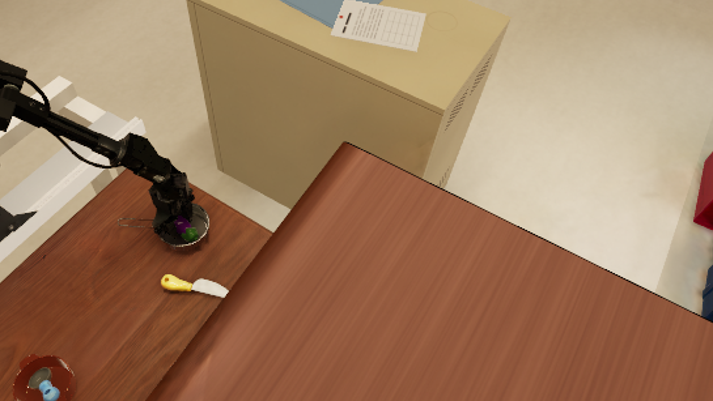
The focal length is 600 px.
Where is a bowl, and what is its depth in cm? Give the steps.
Location: (26, 400)
Opposite edges: (13, 384), (75, 384)
Size in the image = 75 − 13 = 62 px
Real size ≈ 9.1 cm
Depth = focal length × real size ÷ size in the image = 600 × 9.1 ÷ 62 = 88.1 cm
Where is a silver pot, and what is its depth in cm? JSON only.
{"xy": [177, 243], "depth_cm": 112.1}
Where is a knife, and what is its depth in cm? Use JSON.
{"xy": [202, 286], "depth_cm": 106.4}
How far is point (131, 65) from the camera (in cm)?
239.5
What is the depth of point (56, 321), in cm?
102.1
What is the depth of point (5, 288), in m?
1.054
